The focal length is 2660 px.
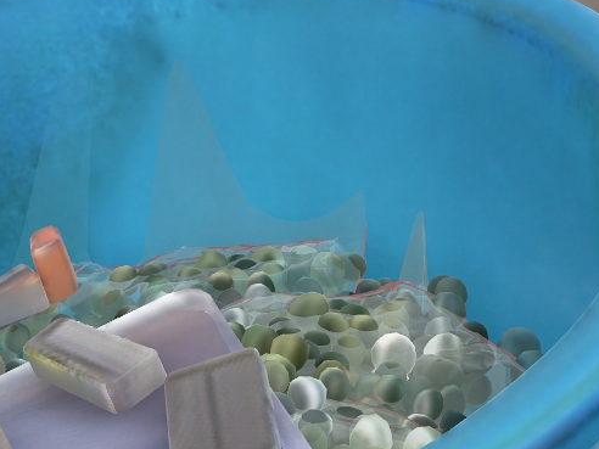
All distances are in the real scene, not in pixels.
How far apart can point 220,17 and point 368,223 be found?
52mm

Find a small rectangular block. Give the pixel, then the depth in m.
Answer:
(87, 370), 0.442 m

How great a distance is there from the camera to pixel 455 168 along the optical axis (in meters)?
0.521

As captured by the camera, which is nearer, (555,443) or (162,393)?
(555,443)

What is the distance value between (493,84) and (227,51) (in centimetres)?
6.8

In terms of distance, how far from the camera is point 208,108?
1.816 ft

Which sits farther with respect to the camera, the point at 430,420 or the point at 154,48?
the point at 154,48

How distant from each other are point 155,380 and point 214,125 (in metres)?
0.122

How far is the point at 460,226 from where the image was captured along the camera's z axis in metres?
0.525

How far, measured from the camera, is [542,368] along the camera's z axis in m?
0.381

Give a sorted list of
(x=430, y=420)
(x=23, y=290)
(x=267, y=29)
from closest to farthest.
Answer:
(x=430, y=420)
(x=23, y=290)
(x=267, y=29)

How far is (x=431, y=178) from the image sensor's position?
527mm

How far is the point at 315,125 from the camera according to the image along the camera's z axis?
1.782 ft

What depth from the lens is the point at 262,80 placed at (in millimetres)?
546

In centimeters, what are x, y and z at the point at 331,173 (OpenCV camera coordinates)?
(0.7, -1.0, 54.5)

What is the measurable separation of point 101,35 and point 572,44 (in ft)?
0.385

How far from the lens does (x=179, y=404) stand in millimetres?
429

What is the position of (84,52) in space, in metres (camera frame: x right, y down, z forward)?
(-0.045, -0.036, 0.557)
